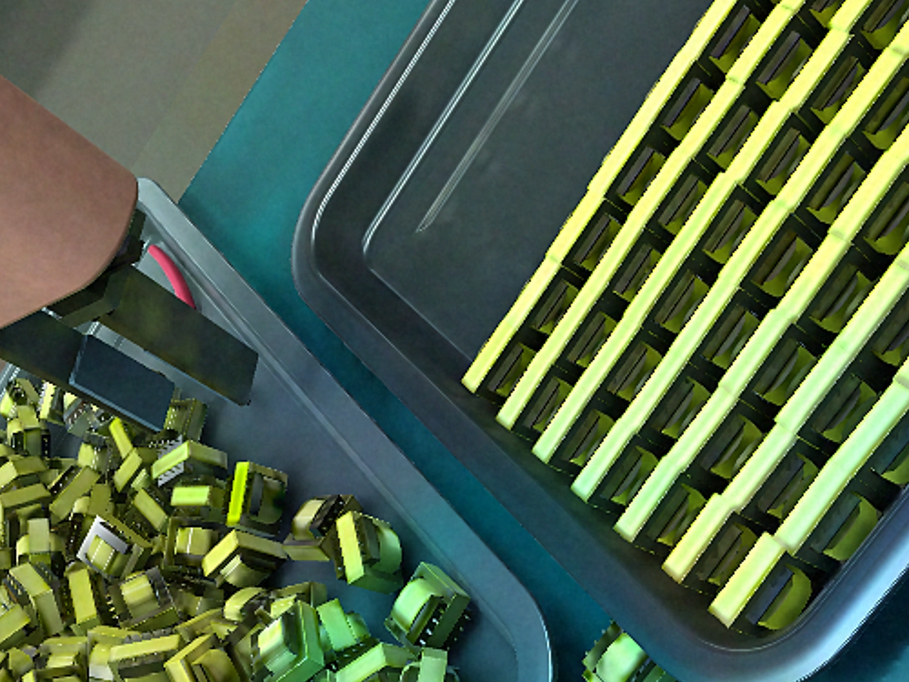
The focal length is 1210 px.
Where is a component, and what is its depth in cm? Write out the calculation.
Pixel: (622, 186)
Opposite edges: (607, 199), (654, 133)
Size in the image = √((654 − 607)² + (199 − 133)²) = 81 px
True size ≈ 2.5 cm
Depth = focal length × true size ÷ size in the image = 1210 × 2.5 ÷ 81 = 37.3 cm
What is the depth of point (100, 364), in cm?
46.2
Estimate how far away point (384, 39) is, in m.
0.526
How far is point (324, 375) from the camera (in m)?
0.454
